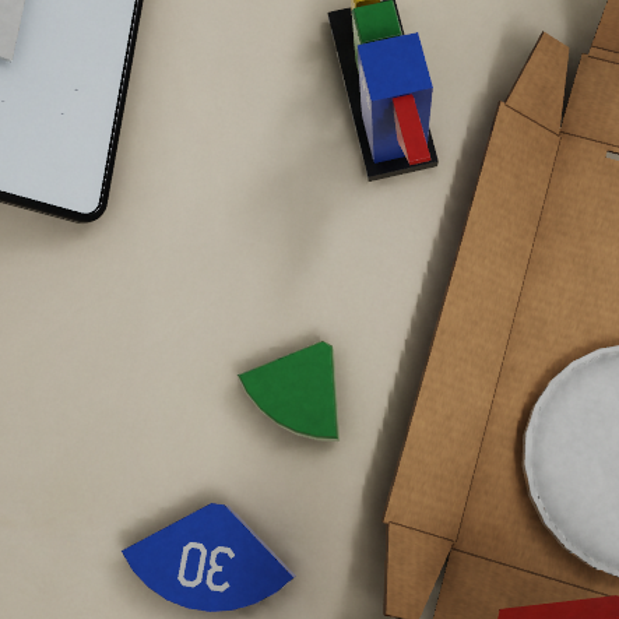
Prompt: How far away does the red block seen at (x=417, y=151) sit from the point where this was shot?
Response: 442mm.

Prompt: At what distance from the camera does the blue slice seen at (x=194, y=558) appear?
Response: 487mm.

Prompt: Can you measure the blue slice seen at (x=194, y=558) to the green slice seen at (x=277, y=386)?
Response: 92mm.

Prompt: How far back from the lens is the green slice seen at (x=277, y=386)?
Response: 501mm.

